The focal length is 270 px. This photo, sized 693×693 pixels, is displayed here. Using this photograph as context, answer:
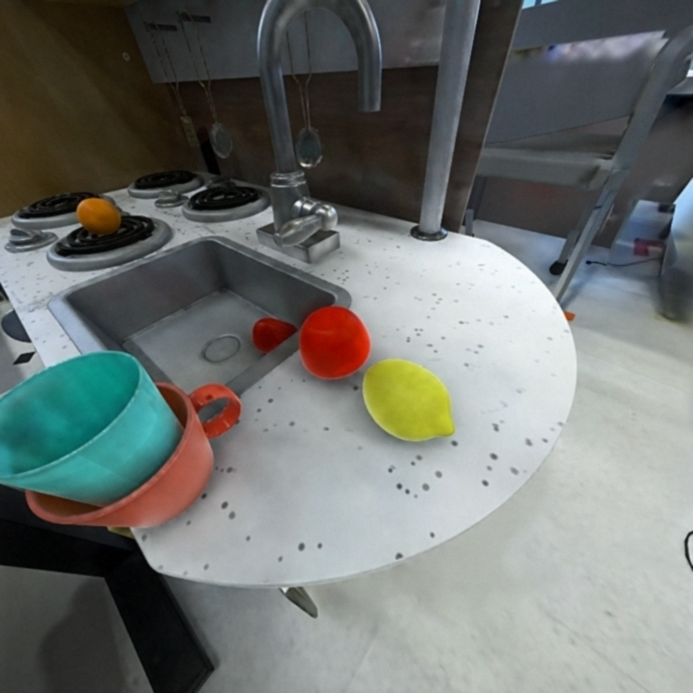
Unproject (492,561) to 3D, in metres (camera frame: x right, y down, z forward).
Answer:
(0.294, 0.434, 0.544)

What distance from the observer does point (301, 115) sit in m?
0.376

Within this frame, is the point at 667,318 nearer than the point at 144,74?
No

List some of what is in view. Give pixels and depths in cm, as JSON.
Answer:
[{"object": "faucet", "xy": [270, 24], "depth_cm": 19.8}, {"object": "orange fruit", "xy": [93, 213], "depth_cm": 30.7}, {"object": "red tomato", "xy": [346, 335], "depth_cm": 15.7}, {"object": "red cup", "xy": [175, 494], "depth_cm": 11.3}, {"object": "tap lever", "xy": [281, 237], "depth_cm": 23.7}, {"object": "hanging utensil", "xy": [219, 146], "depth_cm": 43.2}]

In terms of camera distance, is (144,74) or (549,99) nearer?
(144,74)

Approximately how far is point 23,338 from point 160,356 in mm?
183

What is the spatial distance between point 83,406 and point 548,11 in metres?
1.095

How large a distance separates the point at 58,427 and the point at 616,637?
83.0 centimetres

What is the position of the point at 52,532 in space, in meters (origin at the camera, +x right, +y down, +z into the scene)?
(-0.437, 0.277, 0.401)

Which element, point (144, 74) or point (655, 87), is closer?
point (144, 74)

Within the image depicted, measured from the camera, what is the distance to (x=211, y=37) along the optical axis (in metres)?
0.367

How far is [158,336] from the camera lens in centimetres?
31.9

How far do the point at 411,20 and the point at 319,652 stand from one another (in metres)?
0.849

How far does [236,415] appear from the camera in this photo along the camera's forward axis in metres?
0.148

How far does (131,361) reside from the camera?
106 millimetres

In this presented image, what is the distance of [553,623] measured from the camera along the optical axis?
0.481m

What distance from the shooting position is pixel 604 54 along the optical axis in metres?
0.593

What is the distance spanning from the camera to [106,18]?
43.4 cm
